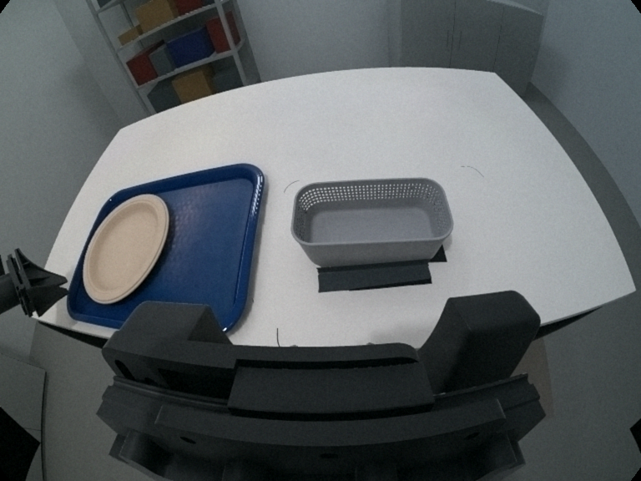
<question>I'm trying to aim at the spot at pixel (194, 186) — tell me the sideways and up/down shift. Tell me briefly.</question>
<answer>Adjust 9.9 inches to the left and 0.4 inches up.</answer>
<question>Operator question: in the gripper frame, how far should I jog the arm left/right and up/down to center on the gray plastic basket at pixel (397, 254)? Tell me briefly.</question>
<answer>Shift 3.2 inches to the right and 1.0 inches down.</answer>
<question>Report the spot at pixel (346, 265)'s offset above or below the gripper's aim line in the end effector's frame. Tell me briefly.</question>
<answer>It's 1.7 inches down.</answer>
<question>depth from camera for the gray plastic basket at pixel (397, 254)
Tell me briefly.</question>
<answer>12.1 inches, roughly.</answer>
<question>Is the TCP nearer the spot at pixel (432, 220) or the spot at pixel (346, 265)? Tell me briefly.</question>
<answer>Go with the spot at pixel (346, 265).</answer>
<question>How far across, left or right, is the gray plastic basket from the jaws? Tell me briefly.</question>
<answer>3.2 inches to the right, more or less.</answer>
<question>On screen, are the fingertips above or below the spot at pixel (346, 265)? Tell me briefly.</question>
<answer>The fingertips appear below the spot at pixel (346, 265) in the frame.</answer>
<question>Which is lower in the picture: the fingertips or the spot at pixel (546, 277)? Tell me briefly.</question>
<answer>The fingertips are lower in the picture.</answer>
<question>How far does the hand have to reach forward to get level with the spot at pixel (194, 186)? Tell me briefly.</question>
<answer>13.7 inches in the pointing direction.</answer>
